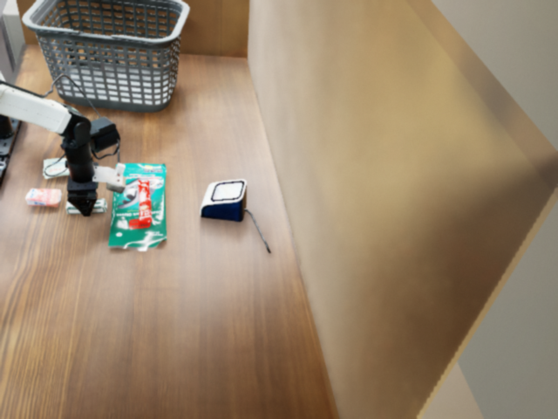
As far as I can tell, the white blue scanner @ (226, 195) is 1.36 metres from the camera.
Compared with the red sachet @ (144, 208), point (192, 151) is farther from the lens by 0.22 metres.
Between the grey plastic basket @ (107, 90) and the green glove package @ (127, 205), the one that lies farther from the camera is the grey plastic basket.
From the red sachet @ (144, 208) to the white blue scanner @ (226, 195) it is 0.21 metres.
